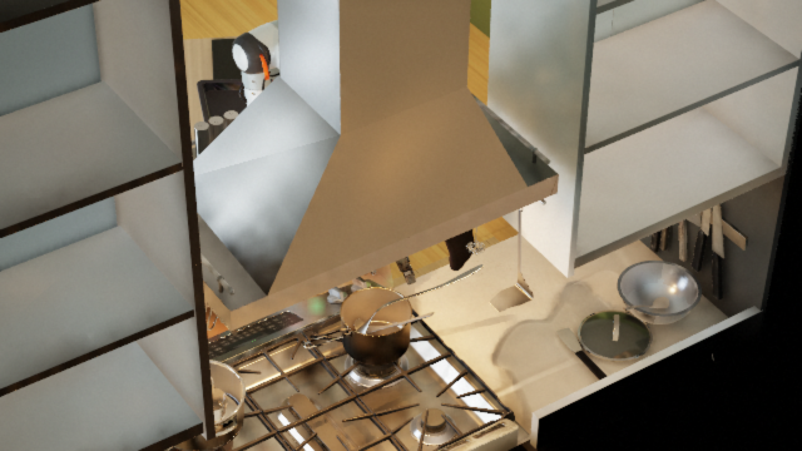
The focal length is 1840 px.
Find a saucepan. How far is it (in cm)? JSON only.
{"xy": [364, 307], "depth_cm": 450.1}
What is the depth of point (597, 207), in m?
4.080
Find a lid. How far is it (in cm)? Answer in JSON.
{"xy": [614, 335], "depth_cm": 450.6}
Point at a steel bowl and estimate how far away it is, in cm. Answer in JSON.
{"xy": [630, 288], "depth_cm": 465.1}
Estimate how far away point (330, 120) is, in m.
3.346
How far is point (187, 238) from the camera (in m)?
3.271
